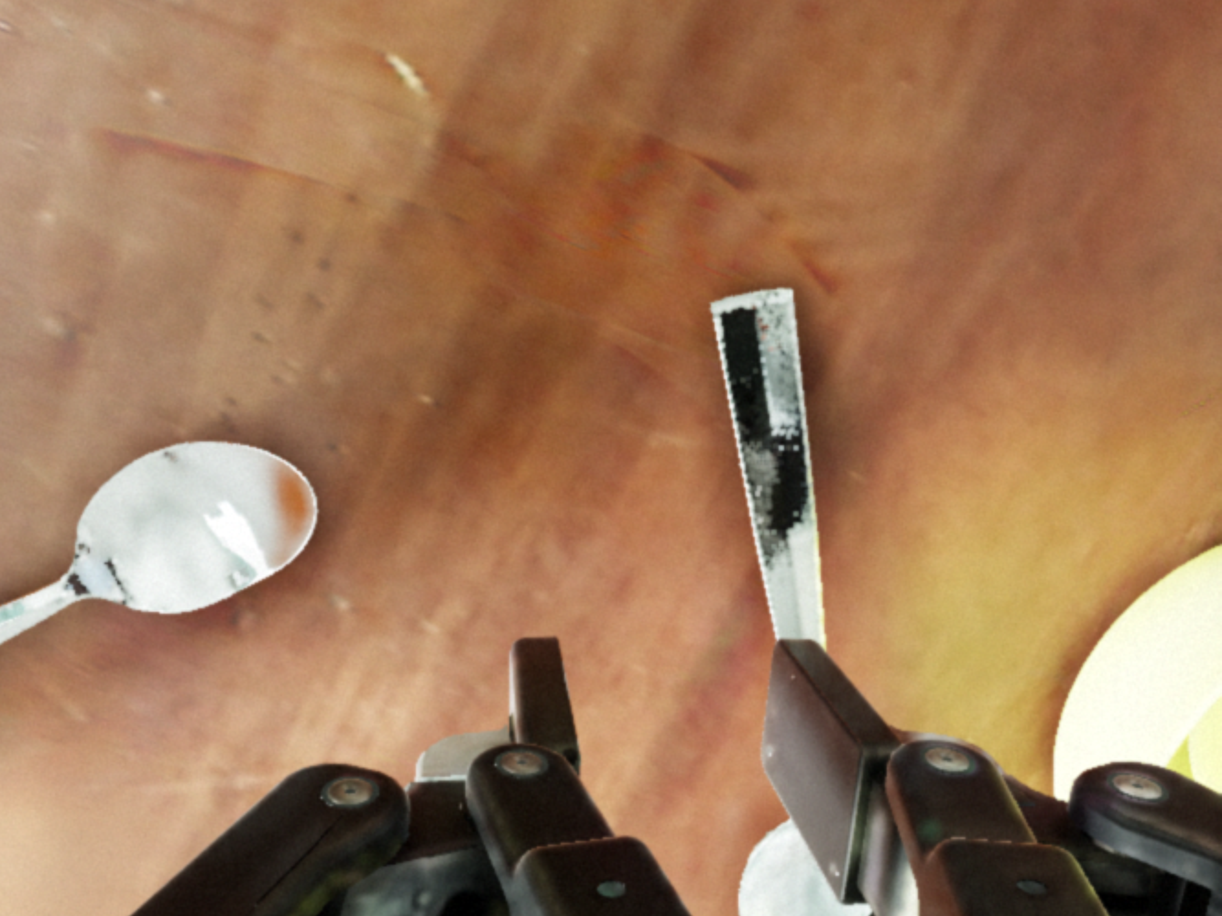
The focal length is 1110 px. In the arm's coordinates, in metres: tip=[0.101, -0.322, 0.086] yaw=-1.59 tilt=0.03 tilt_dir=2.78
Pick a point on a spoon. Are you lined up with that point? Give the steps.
Spoon: at (185, 561)
Going straight down, the gripper lands at: (615, 570)
Gap right in the picture ≈ -0.083 m
Gap up in the picture ≈ 0.002 m
Picture right, in the arm's axes = (cos(yaw), sin(yaw)) = (cos(-1.59), sin(-1.59)) = (-0.019, -1.000)
Picture up, in the arm's axes = (-sin(yaw), cos(yaw)) = (1.000, -0.019)
Move = gap right · picture right + gap up · picture up = -0.083 · (-0.019, -1.000) + 0.002 · (1.000, -0.019) = (0.004, 0.083) m
New position = tip + move = (0.101, -0.322) + (0.004, 0.083) = (0.105, -0.239) m
Distance to move = √(0.004² + 0.083²) = 0.083 m
Lined up (within 0.02 m)? 0.083 ≥ 0.02, so no
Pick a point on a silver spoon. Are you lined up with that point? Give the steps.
Silver spoon: at (766, 336)
Going straight down, the gripper lands at: (615, 570)
Gap right in the picture ≈ 0.024 m
Gap up in the picture ≈ 0.047 m
Picture right, in the arm's axes = (cos(yaw), sin(yaw)) = (cos(-1.59), sin(-1.59)) = (-0.019, -1.000)
Picture up, in the arm's axes = (-sin(yaw), cos(yaw)) = (1.000, -0.019)
Move = gap right · picture right + gap up · picture up = 0.024 · (-0.019, -1.000) + 0.047 · (1.000, -0.019) = (0.047, -0.025) m
New position = tip + move = (0.101, -0.322) + (0.047, -0.025) = (0.148, -0.347) m
Distance to move = √(0.047² + (-0.025)²) = 0.053 m
Lined up (within 0.02 m)? 0.053 ≥ 0.02, so no
